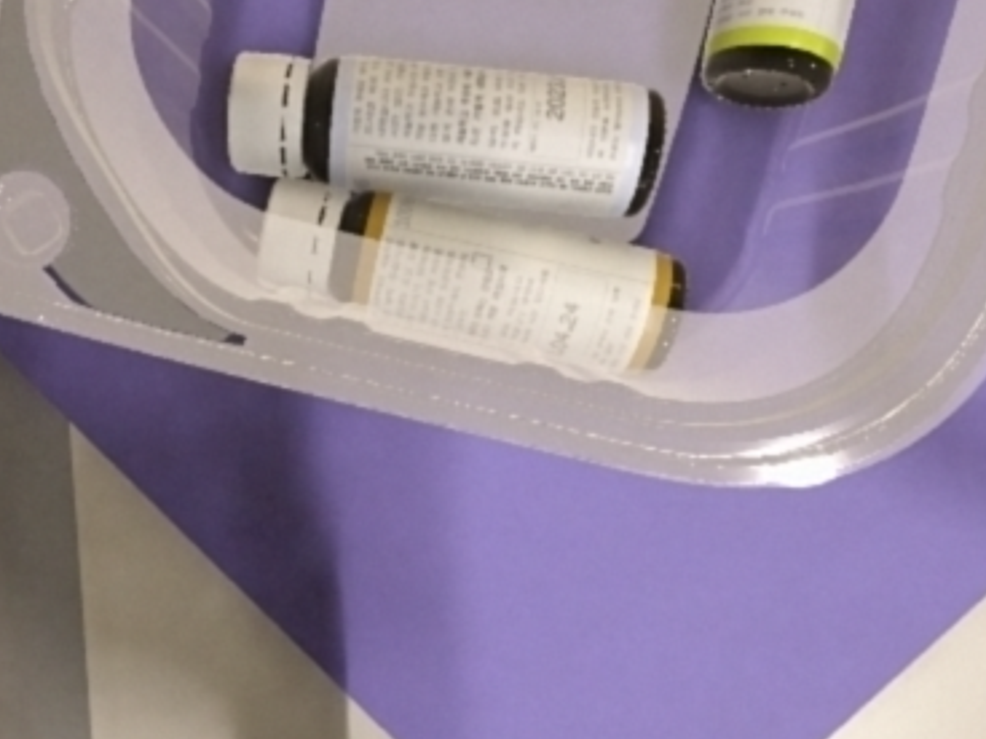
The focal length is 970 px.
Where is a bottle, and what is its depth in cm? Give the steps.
Position in the image: (346, 129)
Edge pixels: (227, 110), (661, 154)
Size in the image = sqrt((661 - 227)^2 + (154 - 110)^2) = 436 px
Physical size: about 7.8 cm
Depth = focal length * physical size / size in the image = 970 * 7.8 / 436 = 17.4 cm
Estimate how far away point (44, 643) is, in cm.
21.7
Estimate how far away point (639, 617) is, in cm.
20.7
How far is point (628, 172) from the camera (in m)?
0.175
